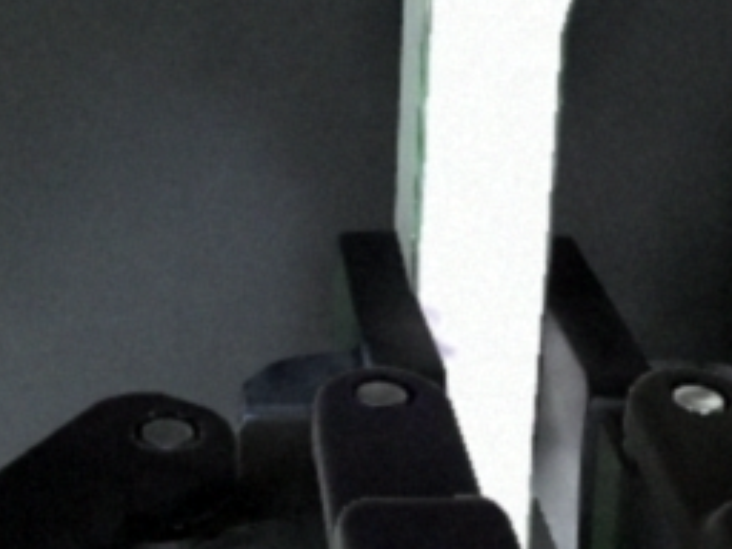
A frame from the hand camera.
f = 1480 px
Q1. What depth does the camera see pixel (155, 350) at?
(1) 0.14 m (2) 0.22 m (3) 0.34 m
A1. (2) 0.22 m

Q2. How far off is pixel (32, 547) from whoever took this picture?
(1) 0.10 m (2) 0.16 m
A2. (1) 0.10 m

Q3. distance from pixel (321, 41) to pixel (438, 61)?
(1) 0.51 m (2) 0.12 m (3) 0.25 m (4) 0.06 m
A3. (4) 0.06 m

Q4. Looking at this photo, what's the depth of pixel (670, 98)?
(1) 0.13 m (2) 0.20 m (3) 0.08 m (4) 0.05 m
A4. (2) 0.20 m

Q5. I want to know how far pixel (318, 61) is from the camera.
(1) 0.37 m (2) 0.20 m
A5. (2) 0.20 m

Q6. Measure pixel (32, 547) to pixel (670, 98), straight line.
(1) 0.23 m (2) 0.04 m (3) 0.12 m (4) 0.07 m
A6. (3) 0.12 m

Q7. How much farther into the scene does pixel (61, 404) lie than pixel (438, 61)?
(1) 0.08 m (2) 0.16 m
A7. (1) 0.08 m

